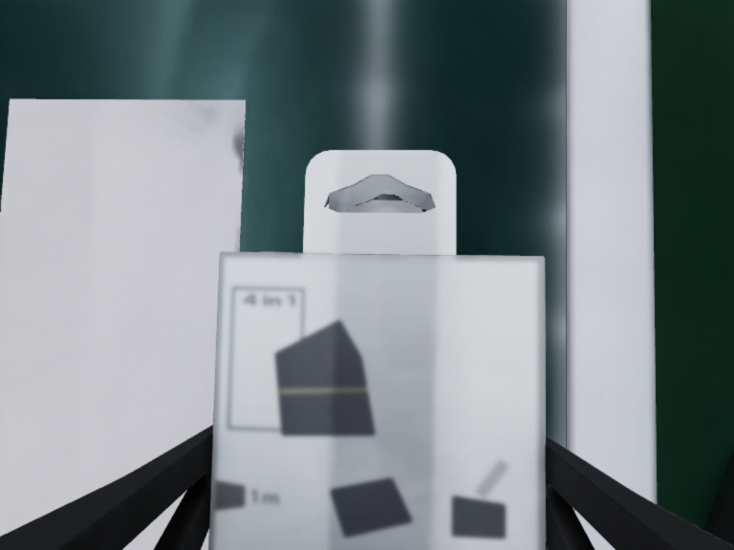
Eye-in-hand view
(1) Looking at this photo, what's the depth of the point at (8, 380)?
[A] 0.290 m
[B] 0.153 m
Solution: [B] 0.153 m
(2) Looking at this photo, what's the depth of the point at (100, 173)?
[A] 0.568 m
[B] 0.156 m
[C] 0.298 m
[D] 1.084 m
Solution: [B] 0.156 m
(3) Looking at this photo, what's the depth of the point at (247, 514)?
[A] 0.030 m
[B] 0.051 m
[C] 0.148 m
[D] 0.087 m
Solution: [D] 0.087 m
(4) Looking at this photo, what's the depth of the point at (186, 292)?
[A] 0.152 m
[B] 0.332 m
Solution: [A] 0.152 m
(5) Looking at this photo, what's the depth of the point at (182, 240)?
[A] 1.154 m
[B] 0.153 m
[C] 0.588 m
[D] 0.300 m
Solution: [B] 0.153 m
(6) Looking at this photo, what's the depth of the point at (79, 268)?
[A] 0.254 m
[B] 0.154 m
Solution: [B] 0.154 m
